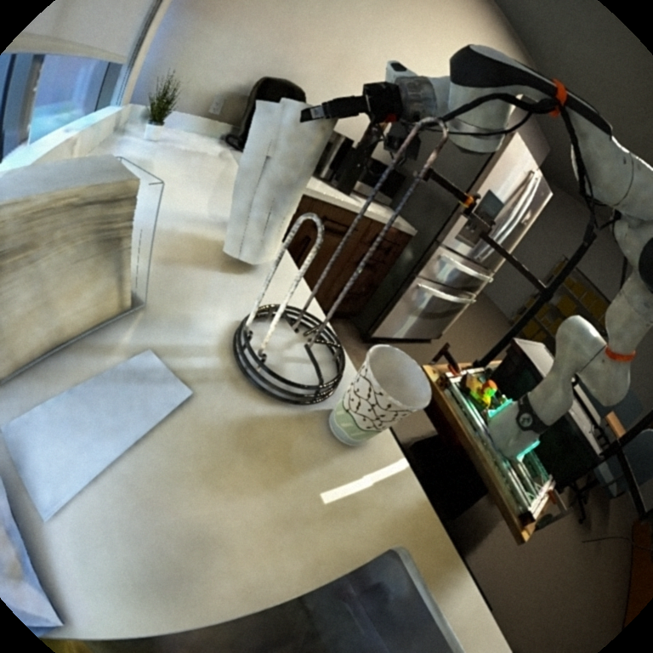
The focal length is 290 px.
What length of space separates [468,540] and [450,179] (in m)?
2.144

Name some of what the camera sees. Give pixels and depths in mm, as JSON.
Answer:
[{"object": "clear napkin holder", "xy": [153, 186], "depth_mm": 240}, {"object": "small potted grass plant", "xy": [155, 130], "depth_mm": 866}, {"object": "paper towel roll", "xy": [291, 166], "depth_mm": 402}, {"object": "black wire paper towel holder", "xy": [238, 332], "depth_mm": 374}, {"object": "patterned paper cup", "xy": [384, 378], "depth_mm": 362}]

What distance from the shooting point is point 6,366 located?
0.554 feet

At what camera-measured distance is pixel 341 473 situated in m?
0.312

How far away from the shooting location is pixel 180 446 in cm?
24.8

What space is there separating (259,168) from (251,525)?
1.535 feet

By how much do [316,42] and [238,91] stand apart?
54.5 cm

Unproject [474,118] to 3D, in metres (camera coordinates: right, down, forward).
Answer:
(0.204, -0.285, 0.294)

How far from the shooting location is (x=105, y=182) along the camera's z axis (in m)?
0.197

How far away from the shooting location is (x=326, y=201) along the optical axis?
4.403ft

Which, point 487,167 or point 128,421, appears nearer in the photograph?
point 128,421

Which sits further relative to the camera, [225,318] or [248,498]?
[225,318]

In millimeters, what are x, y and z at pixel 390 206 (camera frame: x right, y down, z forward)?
(463, -867, 1954)

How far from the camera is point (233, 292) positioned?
1.506 ft

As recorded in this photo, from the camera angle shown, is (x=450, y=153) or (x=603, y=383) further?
(x=450, y=153)

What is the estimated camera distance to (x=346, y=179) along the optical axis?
146.3 centimetres

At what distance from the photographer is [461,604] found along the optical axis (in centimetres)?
21.5

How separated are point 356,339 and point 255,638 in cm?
195.9
